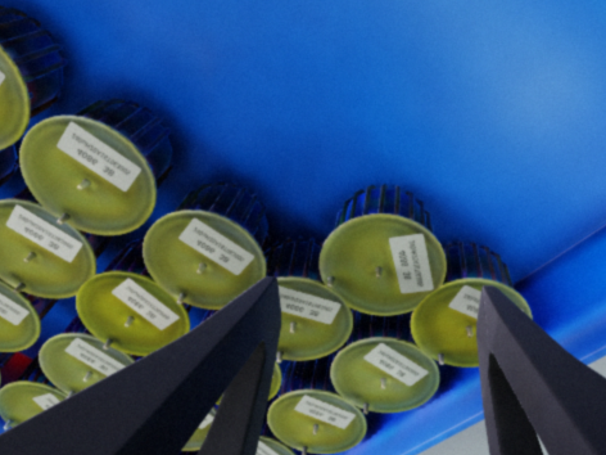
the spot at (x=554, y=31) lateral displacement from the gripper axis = 4 centimeters right
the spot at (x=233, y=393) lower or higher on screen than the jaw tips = lower
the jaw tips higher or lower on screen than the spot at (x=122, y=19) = lower
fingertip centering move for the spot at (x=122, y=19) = 7 centimeters left, 5 centimeters up
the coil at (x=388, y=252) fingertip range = 2 centimeters
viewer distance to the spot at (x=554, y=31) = 13 centimeters
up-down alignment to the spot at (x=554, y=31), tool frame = 5 centimeters up
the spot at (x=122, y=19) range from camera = 13 centimeters
